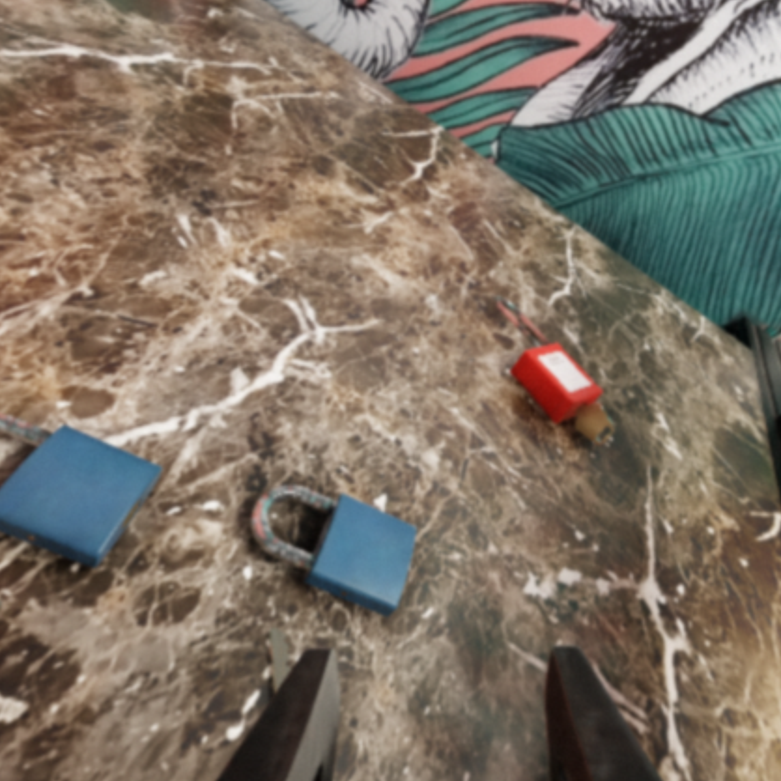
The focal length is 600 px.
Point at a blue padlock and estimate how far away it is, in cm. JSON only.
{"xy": [372, 557], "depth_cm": 22.4}
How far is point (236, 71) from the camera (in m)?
0.479
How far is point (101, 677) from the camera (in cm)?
17.1
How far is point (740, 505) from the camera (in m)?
0.418
